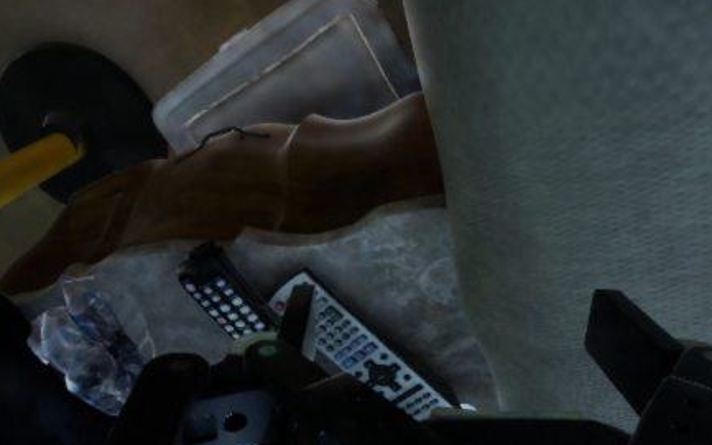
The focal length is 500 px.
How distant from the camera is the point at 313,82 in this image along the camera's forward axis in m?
0.75

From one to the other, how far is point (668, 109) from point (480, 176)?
76 millimetres

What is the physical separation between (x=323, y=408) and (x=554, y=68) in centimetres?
14.9

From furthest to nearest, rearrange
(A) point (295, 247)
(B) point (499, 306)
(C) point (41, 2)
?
(C) point (41, 2)
(A) point (295, 247)
(B) point (499, 306)

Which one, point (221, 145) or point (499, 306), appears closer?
point (499, 306)

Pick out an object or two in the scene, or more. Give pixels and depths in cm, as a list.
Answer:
- black remote control [222,304]: 40.0 cm
- crumpled plastic bag [101,306]: 40.5 cm

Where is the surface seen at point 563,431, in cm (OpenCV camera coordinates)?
(3.8, 3.9, 9.1)

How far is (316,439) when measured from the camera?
0.09m

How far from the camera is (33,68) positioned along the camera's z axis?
943 mm

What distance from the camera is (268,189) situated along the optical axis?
0.49m

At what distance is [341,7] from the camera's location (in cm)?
68.5

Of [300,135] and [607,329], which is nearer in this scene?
[607,329]

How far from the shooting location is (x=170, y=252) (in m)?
0.42

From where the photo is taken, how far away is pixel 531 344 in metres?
0.26

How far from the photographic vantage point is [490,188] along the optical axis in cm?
22.5

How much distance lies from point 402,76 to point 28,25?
0.71 meters

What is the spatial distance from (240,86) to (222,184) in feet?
1.05

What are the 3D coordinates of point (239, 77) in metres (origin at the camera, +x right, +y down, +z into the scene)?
(-0.173, -0.212, 0.753)
